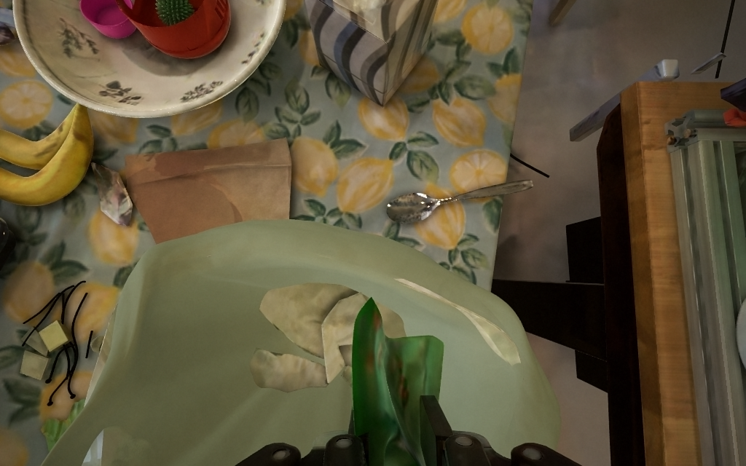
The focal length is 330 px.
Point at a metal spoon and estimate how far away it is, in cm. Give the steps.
Position in the image: (409, 210)
Edges: (386, 212), (532, 183)
Apparent size = √((532 - 386)² + (212 - 183)²) = 149 px
True size ≈ 20.8 cm
Depth = focal length × true size / apparent size = 330 × 20.8 / 149 = 46.1 cm
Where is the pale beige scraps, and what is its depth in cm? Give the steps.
Position in the image: (322, 319)
Edges: (299, 389), (318, 282)
Apparent size = √((318 - 299)² + (389 - 282)²) = 109 px
True size ≈ 11.4 cm
Depth = focal length × true size / apparent size = 330 × 11.4 / 109 = 34.5 cm
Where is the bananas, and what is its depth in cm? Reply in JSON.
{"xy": [74, 135], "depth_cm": 41.8}
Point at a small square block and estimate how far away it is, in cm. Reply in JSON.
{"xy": [30, 367], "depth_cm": 40.9}
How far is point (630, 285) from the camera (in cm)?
43.0
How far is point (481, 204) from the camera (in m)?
0.452
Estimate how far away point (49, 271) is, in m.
0.428
